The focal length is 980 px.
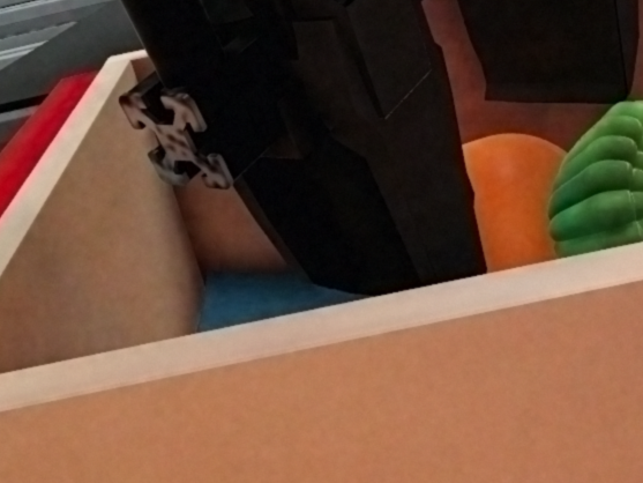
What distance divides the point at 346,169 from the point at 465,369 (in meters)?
0.046

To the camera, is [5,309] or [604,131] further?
[604,131]

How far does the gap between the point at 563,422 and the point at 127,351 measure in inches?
1.50

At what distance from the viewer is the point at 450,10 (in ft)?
0.590

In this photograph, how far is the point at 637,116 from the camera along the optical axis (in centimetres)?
13.6

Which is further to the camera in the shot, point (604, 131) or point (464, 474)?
point (604, 131)

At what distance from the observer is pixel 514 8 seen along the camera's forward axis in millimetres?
153

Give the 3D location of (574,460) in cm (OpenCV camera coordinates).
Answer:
(2.2, 1.9, 8.5)

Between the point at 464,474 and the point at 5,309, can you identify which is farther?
the point at 5,309

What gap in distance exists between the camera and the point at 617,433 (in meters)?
0.083

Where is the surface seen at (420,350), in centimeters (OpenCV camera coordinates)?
(0.8, 0.9, 8.0)

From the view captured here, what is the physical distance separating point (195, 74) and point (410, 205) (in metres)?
0.028

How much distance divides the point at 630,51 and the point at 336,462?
0.095 m

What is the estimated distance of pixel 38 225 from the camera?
4.81 inches

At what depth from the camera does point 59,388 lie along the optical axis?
0.084 meters

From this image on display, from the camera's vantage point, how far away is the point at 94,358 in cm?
8.7

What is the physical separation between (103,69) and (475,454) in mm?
122

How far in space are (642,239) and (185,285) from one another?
0.299 feet

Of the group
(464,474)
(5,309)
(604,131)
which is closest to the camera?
(464,474)

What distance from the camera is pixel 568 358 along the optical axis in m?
0.080

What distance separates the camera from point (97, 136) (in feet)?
0.506

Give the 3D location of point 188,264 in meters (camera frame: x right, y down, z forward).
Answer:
(-0.025, 0.004, 0.194)

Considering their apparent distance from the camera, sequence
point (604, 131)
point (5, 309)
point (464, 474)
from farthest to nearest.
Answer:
1. point (604, 131)
2. point (5, 309)
3. point (464, 474)
